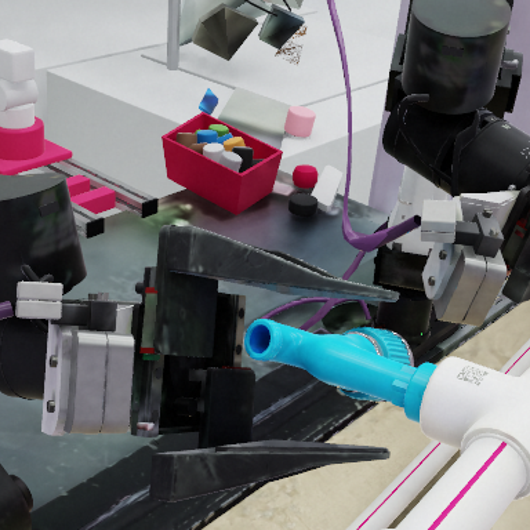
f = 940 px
Input: I'm about to grab the pink cylinder near [302, 120]. How wide is it? In centimetres, please. Return JSON.
Output: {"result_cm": 5}
Input: Could you figure out which of the blue water faucet and the red box near [258, 180] is farther away? Return JSON.
Output: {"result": "red box"}
